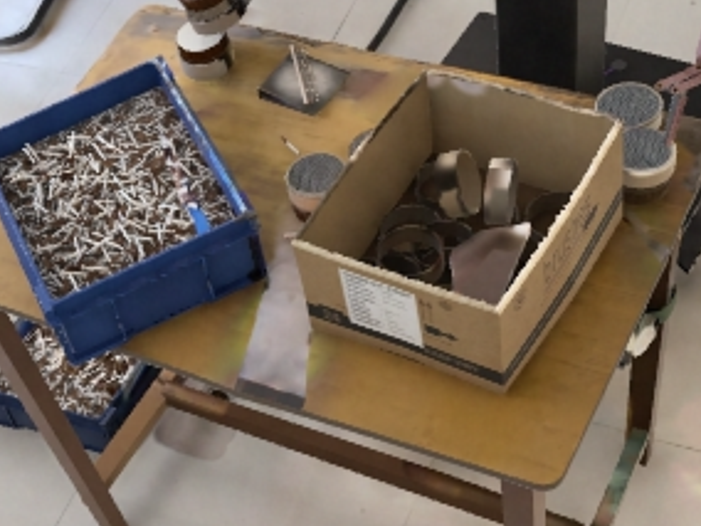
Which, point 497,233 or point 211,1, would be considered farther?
point 211,1

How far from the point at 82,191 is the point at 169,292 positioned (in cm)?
20.5

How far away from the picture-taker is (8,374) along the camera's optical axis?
215.0cm

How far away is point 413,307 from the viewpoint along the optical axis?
1684mm

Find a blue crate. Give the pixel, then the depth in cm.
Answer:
(97, 317), 179.9 cm

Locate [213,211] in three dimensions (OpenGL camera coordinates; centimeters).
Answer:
(-17.9, 6.8, -186.7)

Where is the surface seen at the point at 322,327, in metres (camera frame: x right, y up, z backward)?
(-0.036, -0.081, -1.819)

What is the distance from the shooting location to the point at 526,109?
1847 millimetres

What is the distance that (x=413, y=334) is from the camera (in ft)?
5.672

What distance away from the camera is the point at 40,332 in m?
2.776

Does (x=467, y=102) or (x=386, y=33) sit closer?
(x=467, y=102)

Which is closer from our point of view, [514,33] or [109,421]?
[514,33]

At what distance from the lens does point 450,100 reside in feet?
6.215

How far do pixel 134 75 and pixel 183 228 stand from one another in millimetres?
290

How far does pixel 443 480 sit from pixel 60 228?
87.7cm

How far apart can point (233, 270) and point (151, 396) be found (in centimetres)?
81.3

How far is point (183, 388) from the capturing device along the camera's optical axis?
260.6cm

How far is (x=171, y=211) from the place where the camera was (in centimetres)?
186.4

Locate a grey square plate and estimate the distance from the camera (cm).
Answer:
(331, 80), 212.5 cm
